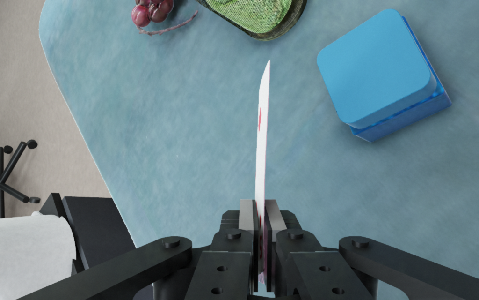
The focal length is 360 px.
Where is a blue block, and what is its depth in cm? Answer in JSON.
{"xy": [378, 54], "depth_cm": 23.4}
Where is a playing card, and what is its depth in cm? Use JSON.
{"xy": [262, 159], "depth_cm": 14.1}
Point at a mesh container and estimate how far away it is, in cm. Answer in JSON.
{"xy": [269, 35], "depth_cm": 36.1}
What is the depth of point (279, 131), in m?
0.342
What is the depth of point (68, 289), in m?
0.082
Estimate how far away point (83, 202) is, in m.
0.585
